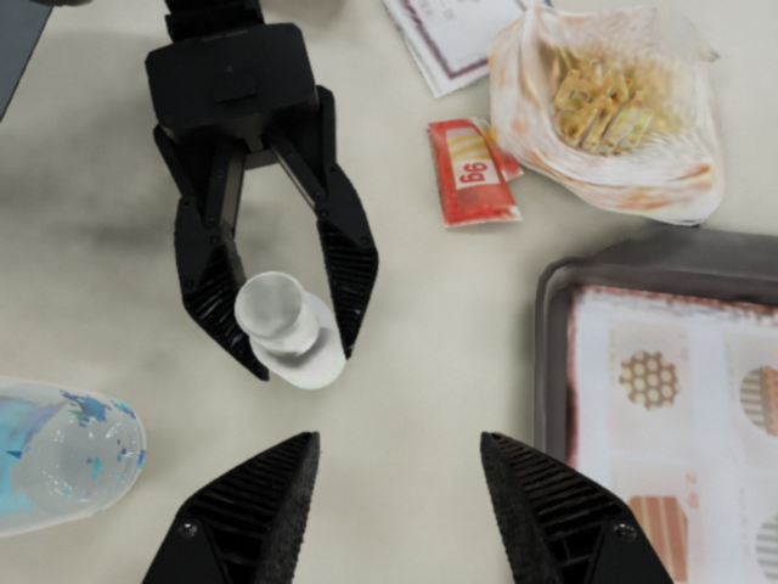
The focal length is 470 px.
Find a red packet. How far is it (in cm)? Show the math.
Location: (460, 141)
Opposite edges: (435, 177), (520, 165)
Span in pixels = √((520 − 435)² + (177 − 165)²) = 86 px
Real span ≈ 6.0 cm
Distance = focal length × real span / span in pixels = 470 × 6.0 / 86 = 32.8 cm
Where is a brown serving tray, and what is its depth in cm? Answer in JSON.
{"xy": [691, 262], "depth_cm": 29.2}
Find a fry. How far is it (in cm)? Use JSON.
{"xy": [619, 79], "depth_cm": 30.9}
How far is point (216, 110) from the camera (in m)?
0.23
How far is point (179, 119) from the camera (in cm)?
22.7
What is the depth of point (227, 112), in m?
0.23
